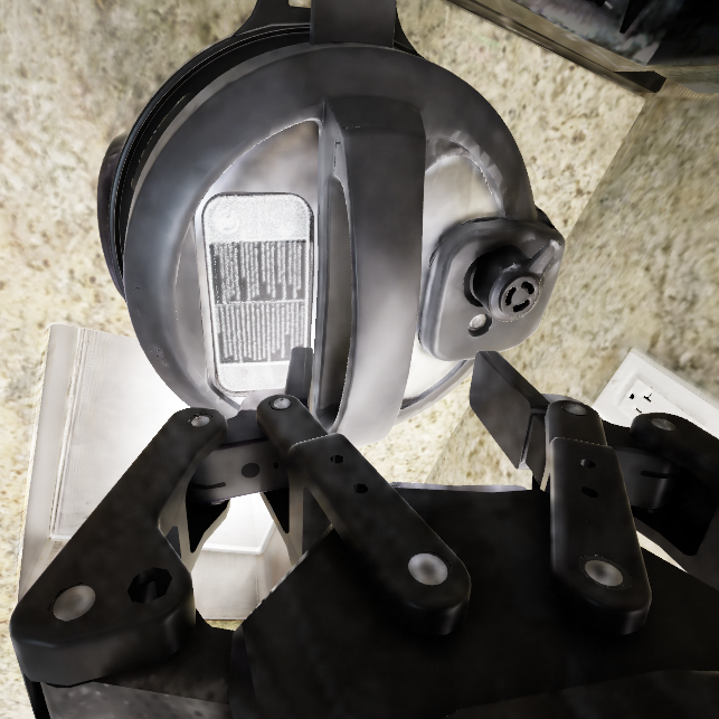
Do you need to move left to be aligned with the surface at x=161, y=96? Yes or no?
yes
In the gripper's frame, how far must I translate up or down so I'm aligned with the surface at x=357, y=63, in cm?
up 10.7cm
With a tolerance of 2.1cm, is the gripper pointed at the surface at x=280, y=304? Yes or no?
no
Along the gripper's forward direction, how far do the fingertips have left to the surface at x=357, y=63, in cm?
6.5cm
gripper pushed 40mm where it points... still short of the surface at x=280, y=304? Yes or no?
yes
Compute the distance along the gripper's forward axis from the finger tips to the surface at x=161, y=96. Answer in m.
0.102m
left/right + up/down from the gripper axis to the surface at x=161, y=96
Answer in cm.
left 10.1cm and up 9.8cm
